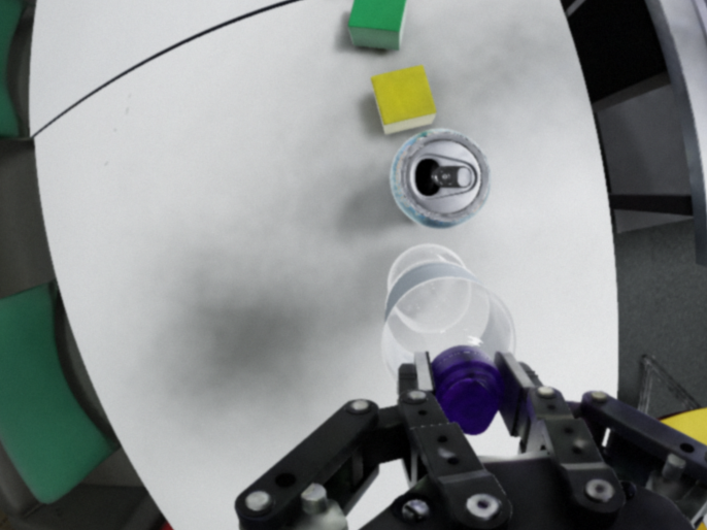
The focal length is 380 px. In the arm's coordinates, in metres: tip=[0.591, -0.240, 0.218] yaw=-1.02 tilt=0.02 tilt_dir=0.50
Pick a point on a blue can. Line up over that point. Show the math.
Blue can: pixel (458, 183)
Where the gripper would land: (426, 280)
Offset right in the image: about 0.007 m
Offset up in the image: about 0.086 m
Image right, in the arm's axes = (cos(yaw), sin(yaw)) = (cos(-1.02), sin(-1.02)) = (0.523, -0.852)
Image up, in the arm's axes = (-sin(yaw), cos(yaw)) = (0.852, 0.523)
Move = offset right * image right + offset up * image up = 0.007 * (0.523, -0.852) + 0.086 * (0.852, 0.523) = (0.077, 0.039) m
New position = tip + move = (0.591, -0.240) + (0.077, 0.039) = (0.668, -0.201) m
Distance to move = sqrt(0.077^2 + 0.039^2) = 0.086 m
Lined up to begin with (within 0.02 m)? 0.086 >= 0.02, so no
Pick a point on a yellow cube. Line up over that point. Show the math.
Yellow cube: pixel (394, 100)
Where the gripper would land: (426, 280)
Offset right in the image: about -0.033 m
Offset up in the image: about 0.169 m
Image right, in the arm's axes = (cos(yaw), sin(yaw)) = (cos(-1.02), sin(-1.02)) = (0.523, -0.852)
Image up, in the arm's axes = (-sin(yaw), cos(yaw)) = (0.852, 0.523)
Move = offset right * image right + offset up * image up = -0.033 * (0.523, -0.852) + 0.169 * (0.852, 0.523) = (0.127, 0.117) m
New position = tip + move = (0.591, -0.240) + (0.127, 0.117) = (0.718, -0.123) m
Distance to move = sqrt(0.127^2 + 0.117^2) = 0.173 m
Lined up to begin with (within 0.02 m)? 0.173 >= 0.02, so no
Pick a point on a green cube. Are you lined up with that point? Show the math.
Green cube: pixel (381, 12)
Where the gripper would land: (426, 280)
Offset right in the image: about -0.046 m
Offset up in the image: about 0.263 m
Image right, in the arm's axes = (cos(yaw), sin(yaw)) = (cos(-1.02), sin(-1.02)) = (0.523, -0.852)
Image up, in the arm's axes = (-sin(yaw), cos(yaw)) = (0.852, 0.523)
Move = offset right * image right + offset up * image up = -0.046 * (0.523, -0.852) + 0.263 * (0.852, 0.523) = (0.200, 0.177) m
New position = tip + move = (0.591, -0.240) + (0.200, 0.177) = (0.791, -0.063) m
Distance to move = sqrt(0.200^2 + 0.177^2) = 0.267 m
Lined up (within 0.02 m)? 0.267 >= 0.02, so no
